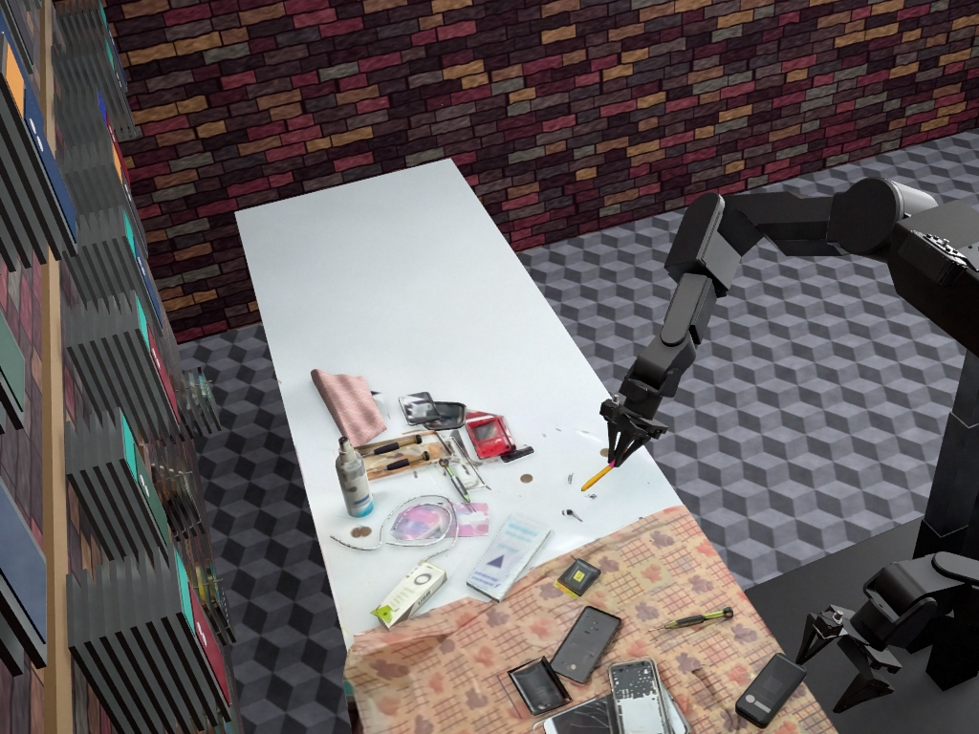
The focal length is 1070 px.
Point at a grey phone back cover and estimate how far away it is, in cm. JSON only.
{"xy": [582, 651], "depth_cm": 163.5}
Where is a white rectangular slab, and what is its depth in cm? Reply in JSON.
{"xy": [511, 550], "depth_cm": 178.9}
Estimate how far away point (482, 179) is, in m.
3.572
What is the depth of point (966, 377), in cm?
170.9
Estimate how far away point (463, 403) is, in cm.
208.7
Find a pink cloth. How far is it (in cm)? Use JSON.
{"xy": [340, 399], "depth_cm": 208.7}
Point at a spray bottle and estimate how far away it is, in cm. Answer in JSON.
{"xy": [361, 496], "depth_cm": 185.9}
